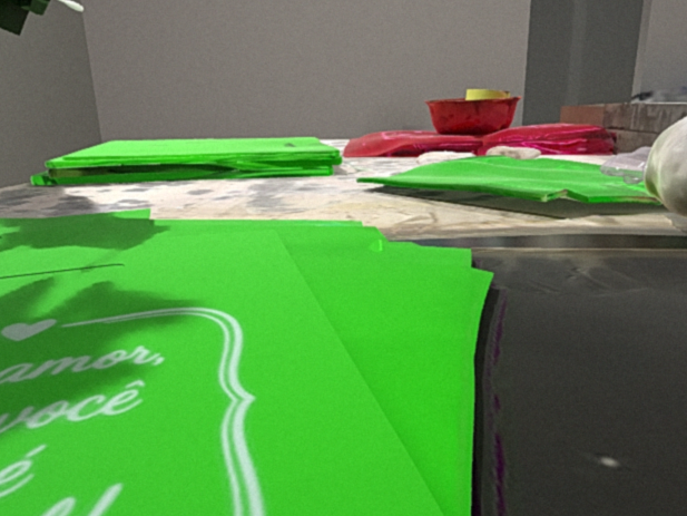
(1) distance camera the green bag at pixel (543,172)
(Unit: centimeters)
Solution: 61.6 centimeters
(2) Distance, the spot at pixel (274,158) to the green bag at pixel (543,172)? (Unit: centimeters)
Solution: 39.5 centimeters
(3) Kindly provide the distance between the spot at pixel (308,354) and the red bowl at pixel (494,116). (Unit: centimeters)
Solution: 99.8 centimeters
(4) In this picture, how far from the camera is the spot at pixel (393,155)? (Unit: centimeters)
Solution: 102.8 centimeters
(5) quick check: the red bowl at pixel (494,116) or the spot at pixel (473,314) closer to cam?
Solution: the spot at pixel (473,314)
(6) How far apart are the spot at pixel (214,455) and the spot at pixel (473,314) in real space, point to point? (Unit: centimeters)
Solution: 14.9 centimeters
(7) Could you estimate how far the spot at pixel (274,158) is from the camera? (Unit: centimeters)
Solution: 79.4 centimeters
(8) How far from the spot at pixel (215,166) is the spot at pixel (76,420)? (Unit: centimeters)
Solution: 62.9 centimeters
